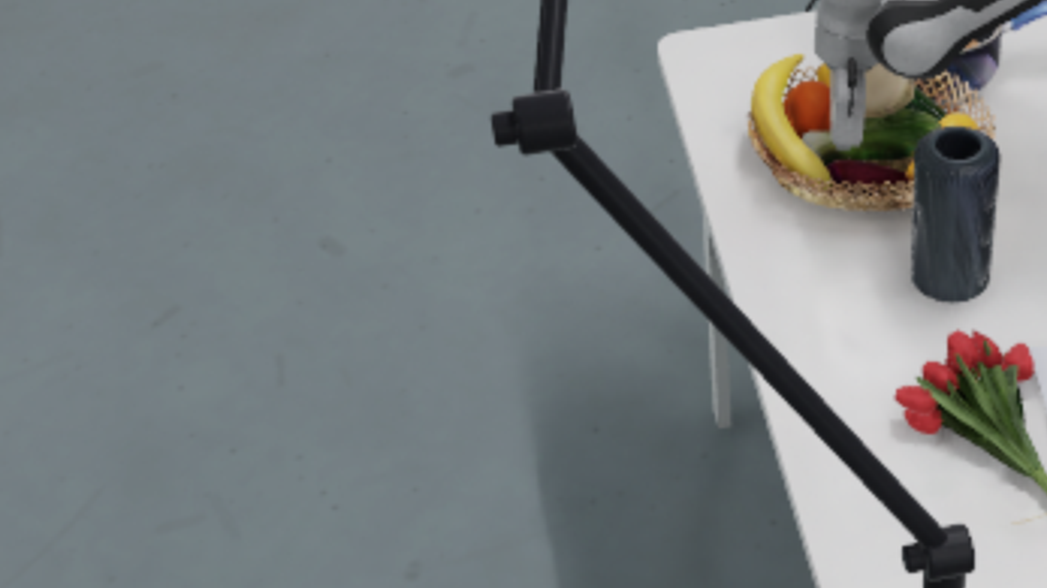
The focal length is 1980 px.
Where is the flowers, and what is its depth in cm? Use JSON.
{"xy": [1000, 423], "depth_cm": 211.3}
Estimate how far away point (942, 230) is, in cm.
224.2
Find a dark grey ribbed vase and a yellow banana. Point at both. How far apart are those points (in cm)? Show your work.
Dark grey ribbed vase: at (957, 200), depth ≈ 220.6 cm
Yellow banana: at (782, 134), depth ≈ 244.5 cm
Difference across the image ≈ 20.4 cm
Depth difference = 244.5 - 220.6 = 23.9 cm
Total distance = √(difference across the image² + depth difference²) = √(20.4² + 23.9²) = 31.4 cm
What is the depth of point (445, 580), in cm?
296.6
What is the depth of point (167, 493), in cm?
311.0
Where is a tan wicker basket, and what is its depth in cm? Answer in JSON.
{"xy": [819, 194], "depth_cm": 243.1}
